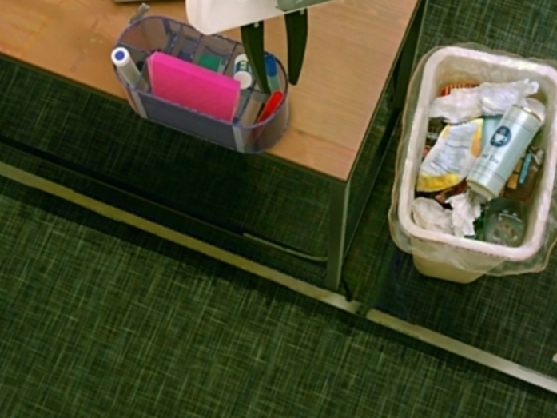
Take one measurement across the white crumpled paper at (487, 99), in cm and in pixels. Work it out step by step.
Real size ≈ 17.1 cm
Edge pixels: (430, 110), (536, 90)
Size in the image = √((536 − 430)² + (110 − 90)²) = 108 px
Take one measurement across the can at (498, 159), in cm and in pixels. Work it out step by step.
Real size ≈ 15.2 cm
Edge pixels: (478, 193), (528, 109)
Size in the image = √((528 − 478)² + (193 − 109)²) = 98 px
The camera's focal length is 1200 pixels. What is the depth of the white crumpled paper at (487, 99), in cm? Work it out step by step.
Distance from the camera = focal length × real size ÷ size in the image = 1200 × 17.1 ÷ 108 = 190.0 cm
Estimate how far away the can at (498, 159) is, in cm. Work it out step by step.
Distance from the camera = focal length × real size ÷ size in the image = 1200 × 15.2 ÷ 98 = 186.1 cm
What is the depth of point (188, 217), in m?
2.162
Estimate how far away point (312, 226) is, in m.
2.244
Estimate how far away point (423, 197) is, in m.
1.923
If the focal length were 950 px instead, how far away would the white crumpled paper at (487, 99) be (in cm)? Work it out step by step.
Distance from the camera = focal length × real size ÷ size in the image = 950 × 17.1 ÷ 108 = 150.4 cm
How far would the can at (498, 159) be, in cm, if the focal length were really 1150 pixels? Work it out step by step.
Distance from the camera = focal length × real size ÷ size in the image = 1150 × 15.2 ÷ 98 = 178.4 cm
